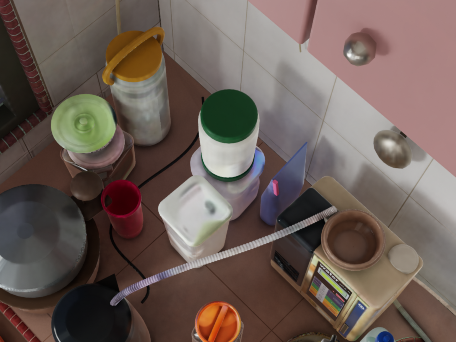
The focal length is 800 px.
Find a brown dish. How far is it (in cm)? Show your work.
Location: (364, 247)
Endpoints: (321, 239), (385, 239)
Size in the image = 385 − 321 = 64 px
True size ≈ 10.5 cm
Depth = focal length × true size ÷ size in the image = 800 × 10.5 ÷ 64 = 131.2 cm
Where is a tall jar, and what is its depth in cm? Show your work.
Location: (141, 115)
Endpoints: (110, 89), (167, 85)
Size in the image = √((167 − 110)² + (89 − 85)²) = 57 px
True size ≈ 11.0 cm
Depth = focal length × true size ÷ size in the image = 800 × 11.0 ÷ 57 = 154.4 cm
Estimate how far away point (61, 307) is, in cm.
133.0
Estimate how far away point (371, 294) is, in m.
1.32
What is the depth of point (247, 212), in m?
1.69
